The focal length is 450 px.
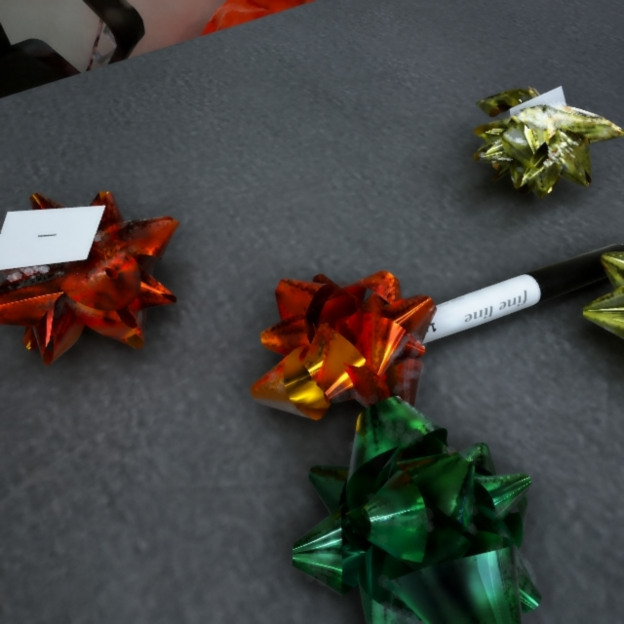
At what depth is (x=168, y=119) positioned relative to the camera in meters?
0.230

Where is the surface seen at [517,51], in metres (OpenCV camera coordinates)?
(0.127, -0.161, 0.277)

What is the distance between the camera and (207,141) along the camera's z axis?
22.1cm

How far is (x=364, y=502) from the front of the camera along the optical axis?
0.118m

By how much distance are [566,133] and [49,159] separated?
0.230 meters

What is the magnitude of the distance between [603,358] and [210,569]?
148mm

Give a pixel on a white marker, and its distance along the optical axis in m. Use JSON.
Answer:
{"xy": [473, 313], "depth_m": 0.156}

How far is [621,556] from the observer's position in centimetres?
12.6

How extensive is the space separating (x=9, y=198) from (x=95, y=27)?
1405mm

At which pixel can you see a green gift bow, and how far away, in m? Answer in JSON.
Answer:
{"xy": [448, 540], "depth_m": 0.107}

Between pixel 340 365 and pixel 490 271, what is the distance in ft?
0.302

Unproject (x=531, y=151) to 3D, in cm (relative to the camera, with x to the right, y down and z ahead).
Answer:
(8.2, -6.0, 16.7)

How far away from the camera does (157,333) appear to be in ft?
0.532

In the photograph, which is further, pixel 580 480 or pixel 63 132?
pixel 63 132

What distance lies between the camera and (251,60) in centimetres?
26.3

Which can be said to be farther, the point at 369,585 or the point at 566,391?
the point at 566,391

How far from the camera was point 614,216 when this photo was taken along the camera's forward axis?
0.652 feet

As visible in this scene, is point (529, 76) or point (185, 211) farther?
point (529, 76)

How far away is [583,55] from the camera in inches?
10.87
